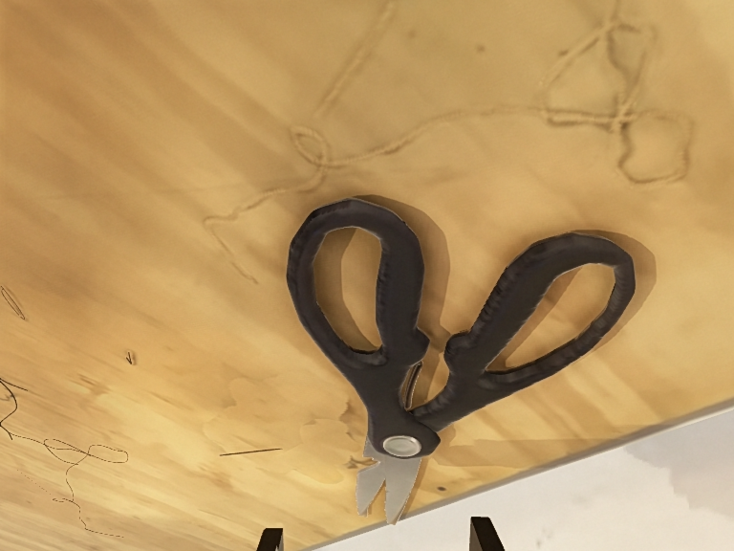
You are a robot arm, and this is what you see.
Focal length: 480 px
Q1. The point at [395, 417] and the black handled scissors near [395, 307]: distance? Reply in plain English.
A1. ~63 mm

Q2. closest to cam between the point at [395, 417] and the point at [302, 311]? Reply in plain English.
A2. Looks like the point at [302, 311].

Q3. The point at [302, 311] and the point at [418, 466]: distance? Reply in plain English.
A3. Close to 112 mm.

